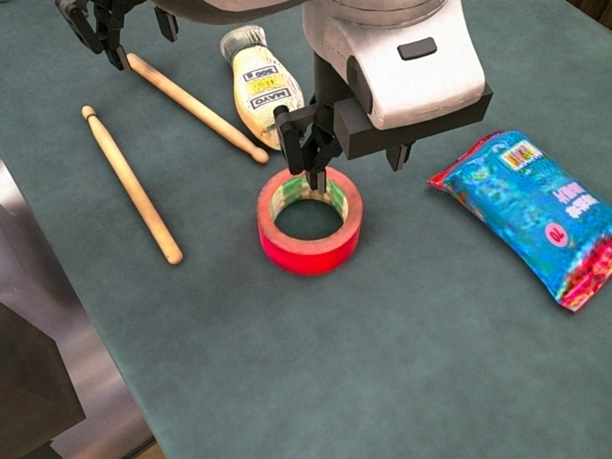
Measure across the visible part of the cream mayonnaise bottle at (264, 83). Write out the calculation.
Physical span ≈ 7.0 cm
Edges: (235, 103), (286, 70)
Span in pixels = √((286 − 235)² + (103 − 70)²) = 61 px
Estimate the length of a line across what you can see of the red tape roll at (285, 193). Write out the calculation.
Physical span ≈ 9.7 cm
Edges: (258, 223), (361, 218)
Span in pixels = √((361 − 258)² + (223 − 218)²) = 103 px
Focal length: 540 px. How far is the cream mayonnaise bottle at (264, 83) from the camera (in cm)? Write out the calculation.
Depth = focal length × physical span ÷ span in pixels = 540 × 7.0 ÷ 61 = 62.0 cm
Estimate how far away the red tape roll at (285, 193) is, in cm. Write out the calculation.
Depth = focal length × physical span ÷ span in pixels = 540 × 9.7 ÷ 103 = 50.9 cm
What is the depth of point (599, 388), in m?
0.471
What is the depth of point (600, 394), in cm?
46.8
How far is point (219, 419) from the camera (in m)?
0.465
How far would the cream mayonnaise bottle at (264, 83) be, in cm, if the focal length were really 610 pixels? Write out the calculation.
Depth = focal length × physical span ÷ span in pixels = 610 × 7.0 ÷ 61 = 70.0 cm
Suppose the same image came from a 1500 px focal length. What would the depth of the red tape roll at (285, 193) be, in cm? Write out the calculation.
Depth = focal length × physical span ÷ span in pixels = 1500 × 9.7 ÷ 103 = 141.3 cm
